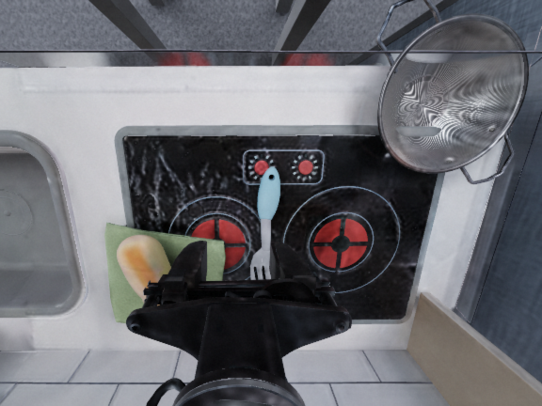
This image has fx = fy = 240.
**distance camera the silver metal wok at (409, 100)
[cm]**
about 20.5 cm

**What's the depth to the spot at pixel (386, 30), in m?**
about 0.790 m

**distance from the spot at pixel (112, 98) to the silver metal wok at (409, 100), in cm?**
about 23.8 cm

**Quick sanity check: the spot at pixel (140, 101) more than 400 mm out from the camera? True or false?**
false

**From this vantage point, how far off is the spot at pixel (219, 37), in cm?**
about 71.7 cm

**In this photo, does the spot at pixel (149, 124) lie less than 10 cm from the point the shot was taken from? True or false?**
false

